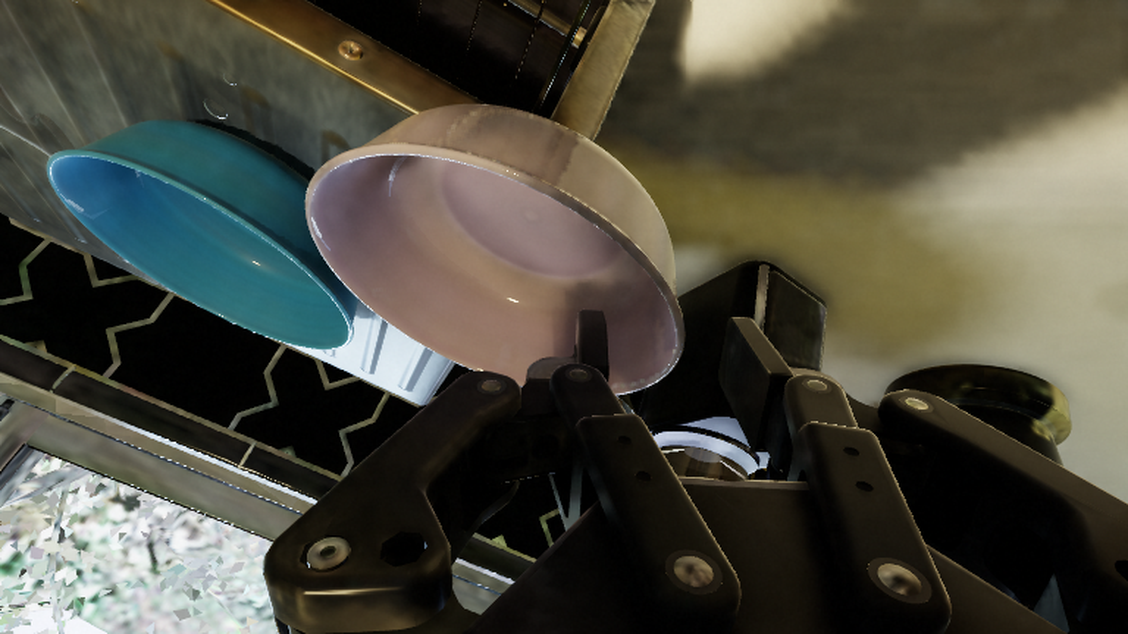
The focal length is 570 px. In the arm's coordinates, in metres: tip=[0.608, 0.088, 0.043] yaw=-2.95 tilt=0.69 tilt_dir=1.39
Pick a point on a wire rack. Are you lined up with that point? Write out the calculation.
Wire rack: at (566, 44)
Where the gripper would land if lowered vertically: (664, 323)
Gap right in the image ≈ -0.071 m
Gap up in the image ≈ 0.001 m
Image right, in the arm's axes = (cos(yaw), sin(yaw)) = (cos(-2.95), sin(-2.95)) = (-0.982, -0.190)
Image up, in the arm's axes = (-sin(yaw), cos(yaw)) = (0.190, -0.982)
Move = gap right × image right + gap up × image up = -0.071 × (-0.982, -0.190) + 0.001 × (0.190, -0.982) = (0.070, 0.013) m
Target = tip + move = (0.608, 0.088) + (0.070, 0.013) = (0.678, 0.101) m
Length of the move = √(0.070² + 0.013²) = 0.071 m
Lined up (within 0.02 m)? 0.071 ≥ 0.02, so no
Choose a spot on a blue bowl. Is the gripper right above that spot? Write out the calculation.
Blue bowl: at (225, 226)
Where the gripper would land if lowered vertically: (664, 323)
Gap right in the image ≈ -0.206 m
Gap up in the image ≈ -0.063 m (measured in the arm's xy plane; from this camera angle, the point appears above the landing spot)
Image right, in the arm's axes = (cos(yaw), sin(yaw)) = (cos(-2.95), sin(-2.95)) = (-0.982, -0.190)
Image up, in the arm's axes = (-sin(yaw), cos(yaw)) = (0.190, -0.982)
Move = gap right × image right + gap up × image up = -0.206 × (-0.982, -0.190) + (-0.063) × (0.190, -0.982) = (0.190, 0.101) m
Target = tip + move = (0.608, 0.088) + (0.190, 0.101) = (0.798, 0.189) m
Length of the move = √(0.190² + 0.101²) = 0.215 m
Lined up (within 0.02 m)? 0.215 ≥ 0.02, so no
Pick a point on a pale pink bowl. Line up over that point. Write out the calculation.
Pale pink bowl: at (450, 250)
Where the gripper would land if lowered vertically: (664, 323)
Gap right in the image ≈ -0.084 m
Gap up in the image ≈ -0.024 m (measured in the arm's xy plane; from this camera angle, the point appears above the landing spot)
Image right, in the arm's axes = (cos(yaw), sin(yaw)) = (cos(-2.95), sin(-2.95)) = (-0.982, -0.190)
Image up, in the arm's axes = (-sin(yaw), cos(yaw)) = (0.190, -0.982)
Move = gap right × image right + gap up × image up = -0.084 × (-0.982, -0.190) + (-0.024) × (0.190, -0.982) = (0.078, 0.040) m
Target = tip + move = (0.608, 0.088) + (0.078, 0.040) = (0.686, 0.128) m
Length of the move = √(0.078² + 0.040²) = 0.088 m
Already lined up (within 0.02 m)? 0.088 ≥ 0.02, so no
